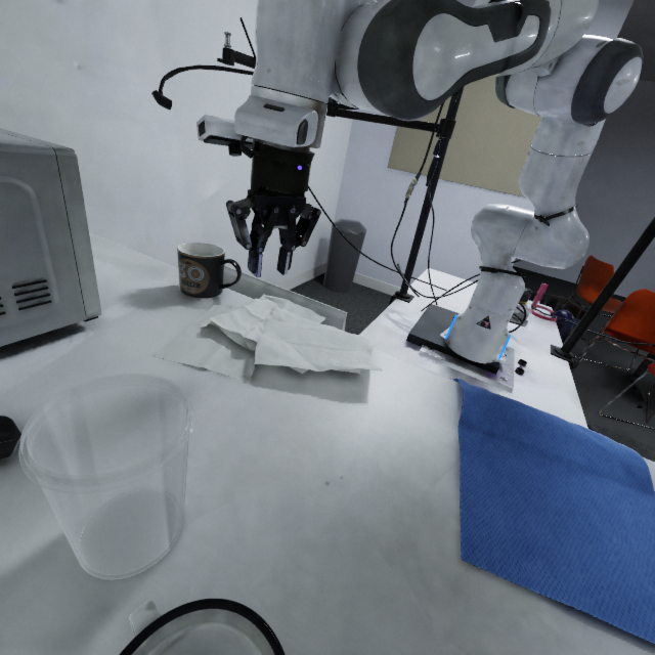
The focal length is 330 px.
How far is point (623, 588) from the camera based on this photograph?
0.31 metres

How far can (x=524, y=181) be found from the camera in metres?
0.70

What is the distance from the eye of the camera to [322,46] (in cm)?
33.4

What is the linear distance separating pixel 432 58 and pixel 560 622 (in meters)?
0.51

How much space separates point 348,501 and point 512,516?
182 mm

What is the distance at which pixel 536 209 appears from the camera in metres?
0.71

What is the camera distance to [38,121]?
1.11 m

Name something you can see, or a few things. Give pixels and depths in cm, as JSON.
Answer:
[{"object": "blue cloth", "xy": [574, 534], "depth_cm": 35.5}, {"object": "black mug", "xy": [202, 274], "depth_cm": 65.5}, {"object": "clear plastic container", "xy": [107, 454], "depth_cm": 28.4}, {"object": "white crumpled paper towels", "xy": [282, 342], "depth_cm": 55.6}, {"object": "white paper towel", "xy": [187, 349], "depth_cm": 51.5}]

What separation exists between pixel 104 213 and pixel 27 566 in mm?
1512

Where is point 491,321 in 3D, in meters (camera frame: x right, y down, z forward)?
(0.424, -0.015, 0.859)

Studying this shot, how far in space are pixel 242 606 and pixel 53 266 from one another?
471 mm

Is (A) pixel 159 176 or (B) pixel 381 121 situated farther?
(A) pixel 159 176

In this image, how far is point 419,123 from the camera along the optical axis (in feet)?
3.52

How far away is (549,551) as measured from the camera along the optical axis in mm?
333

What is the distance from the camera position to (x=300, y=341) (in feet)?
1.87

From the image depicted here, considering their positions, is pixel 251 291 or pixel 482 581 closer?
pixel 482 581

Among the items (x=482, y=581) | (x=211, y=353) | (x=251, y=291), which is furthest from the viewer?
(x=251, y=291)

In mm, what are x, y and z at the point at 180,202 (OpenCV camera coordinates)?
(-759, -648, 1719)
